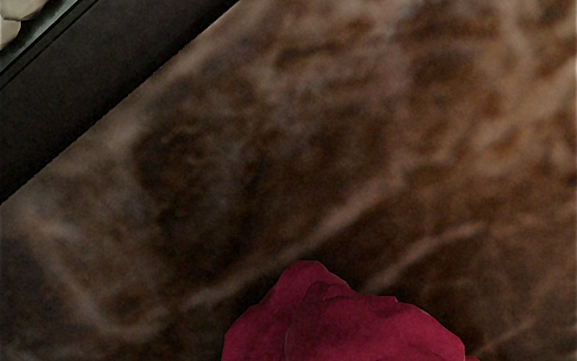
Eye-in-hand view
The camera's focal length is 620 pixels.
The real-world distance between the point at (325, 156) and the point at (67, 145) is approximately 31 mm.
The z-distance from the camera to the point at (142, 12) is 66 mm.
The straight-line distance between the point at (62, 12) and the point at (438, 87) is 46 mm.
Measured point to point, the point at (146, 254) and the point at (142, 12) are 30 mm apart.
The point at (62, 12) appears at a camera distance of 74 mm.
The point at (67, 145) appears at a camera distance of 73 mm.
